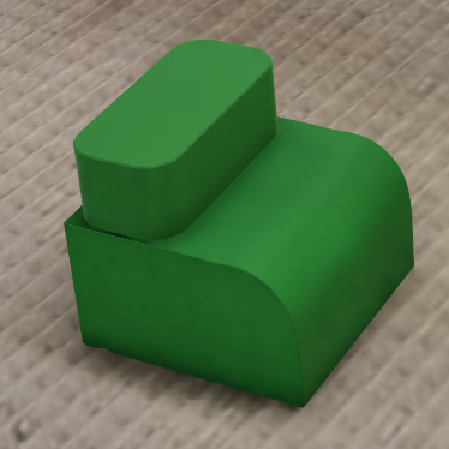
the green brick at pixel (313, 231) width across - 8.4 centimeters
the green brick at pixel (313, 231) depth from viewpoint - 45.4 centimeters
